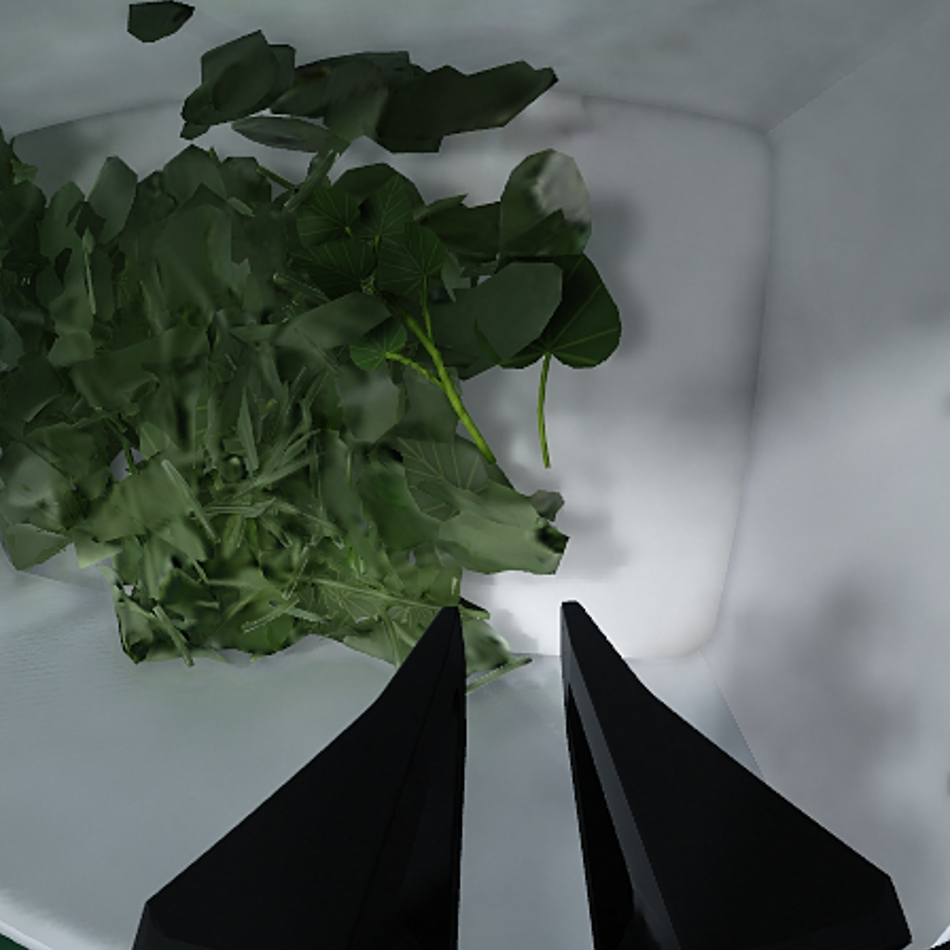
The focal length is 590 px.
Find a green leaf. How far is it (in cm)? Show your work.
Position in the image: (584, 325)
Edges: (514, 368), (618, 311)
Apparent size = sqrt((618 - 514)^2 + (368 - 311)^2) = 119 px
True size: about 6.0 cm
Depth = focal length * true size / apparent size = 590 * 6.0 / 119 = 29.7 cm
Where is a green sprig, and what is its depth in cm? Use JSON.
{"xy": [382, 210], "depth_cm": 27.7}
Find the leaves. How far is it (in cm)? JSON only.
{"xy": [215, 338], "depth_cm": 29.1}
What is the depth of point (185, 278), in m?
0.286
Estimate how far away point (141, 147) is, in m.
0.330
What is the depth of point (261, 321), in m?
0.321
